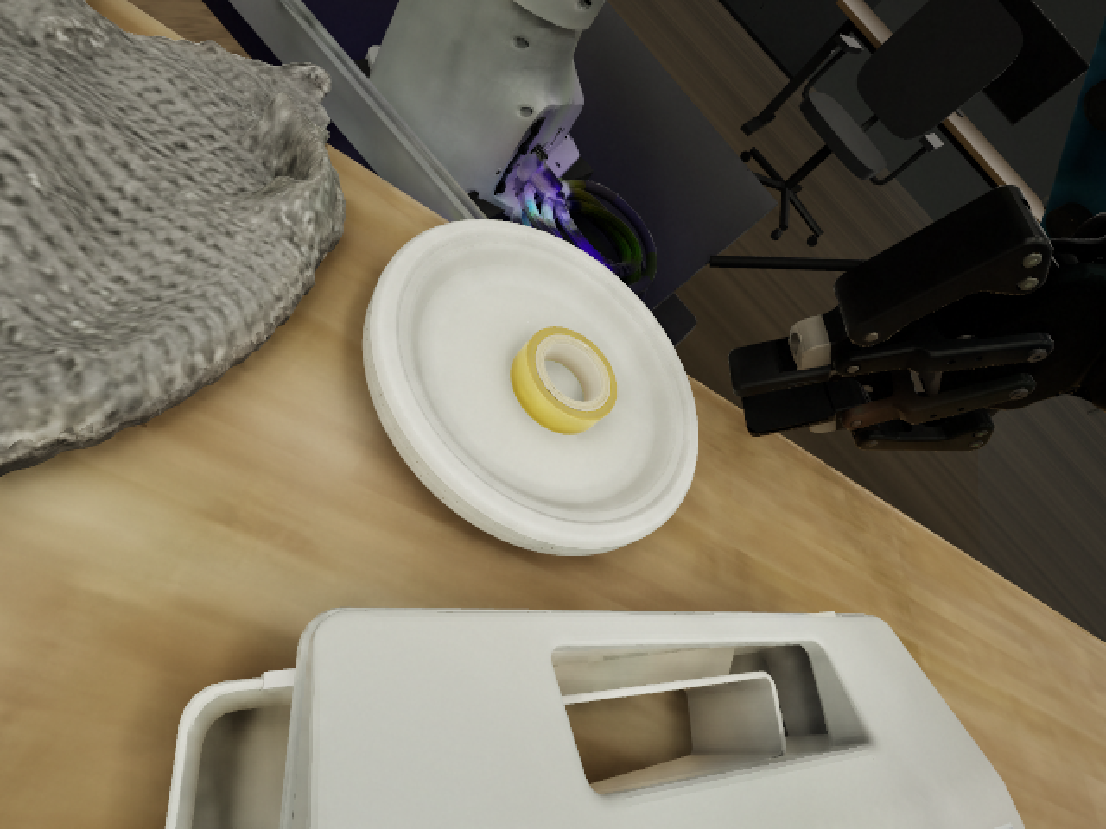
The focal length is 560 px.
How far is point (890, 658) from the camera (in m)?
0.21
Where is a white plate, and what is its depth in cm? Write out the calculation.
Location: (417, 322)
Edge pixels: (394, 254), (663, 523)
Apparent size = √((663 - 394)² + (523 - 254)²) = 380 px
Actual size ≈ 14.5 cm
Distance from the camera = focal length × actual size / apparent size = 560 × 14.5 / 380 = 21.4 cm
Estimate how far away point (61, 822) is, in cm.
12.0
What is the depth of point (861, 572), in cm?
31.8
